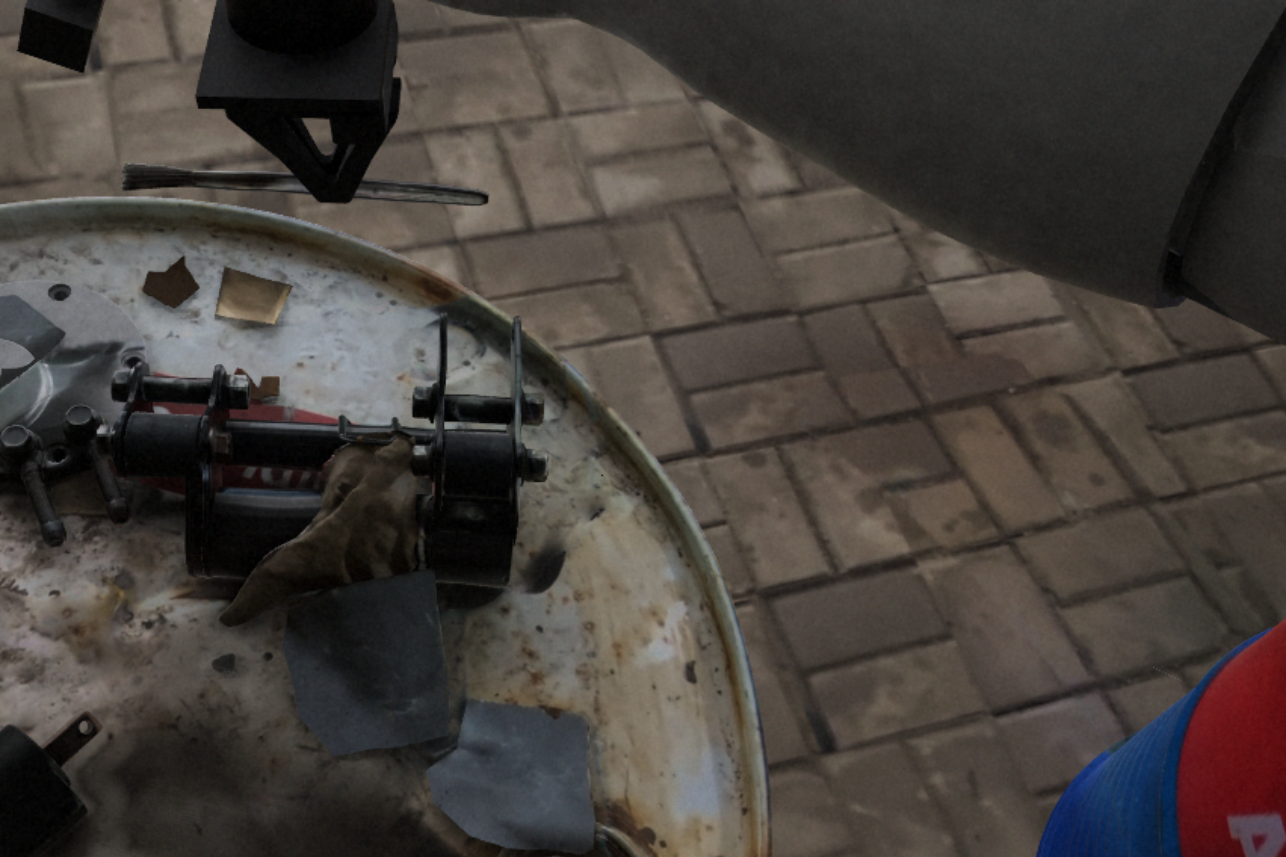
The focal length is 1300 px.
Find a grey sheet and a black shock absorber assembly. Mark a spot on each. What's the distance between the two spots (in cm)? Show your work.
Grey sheet: pixel (514, 764), depth: about 55.3 cm
Black shock absorber assembly: pixel (213, 535), depth: about 56.5 cm
Gap in the image plane: about 16.2 cm
Depth gap = 56.5 - 55.3 = 1.2 cm
Straight-line distance = sqrt(gap in the image plane^2 + depth gap^2) = sqrt(16.2^2 + 1.2^2) = 16.2 cm
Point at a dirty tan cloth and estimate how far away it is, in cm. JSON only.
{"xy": [345, 549], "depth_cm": 56.3}
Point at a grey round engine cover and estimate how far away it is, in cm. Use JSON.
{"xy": [68, 383], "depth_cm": 63.6}
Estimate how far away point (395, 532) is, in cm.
56.8
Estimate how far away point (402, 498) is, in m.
0.571
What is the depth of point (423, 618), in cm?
56.6
